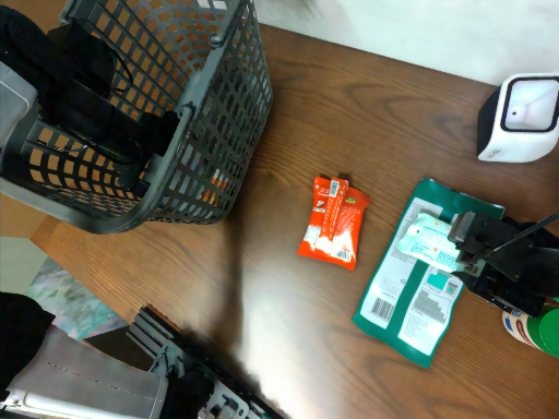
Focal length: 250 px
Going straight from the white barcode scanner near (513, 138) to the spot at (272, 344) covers 21.6 inches.
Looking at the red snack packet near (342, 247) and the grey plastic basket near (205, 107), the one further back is the grey plastic basket.
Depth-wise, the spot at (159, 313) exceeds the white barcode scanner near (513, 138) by 5.6 inches.
